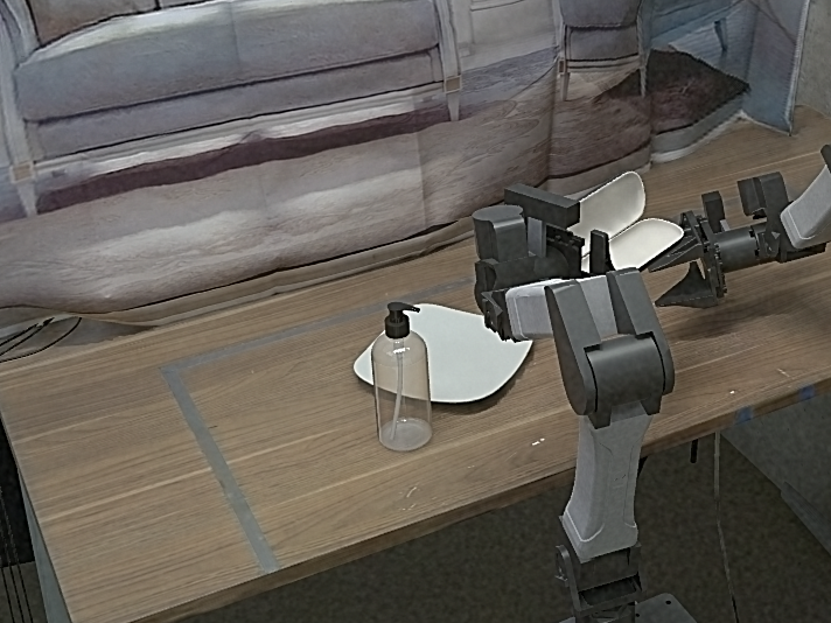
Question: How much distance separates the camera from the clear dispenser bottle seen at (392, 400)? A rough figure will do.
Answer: Estimated at 6 feet.

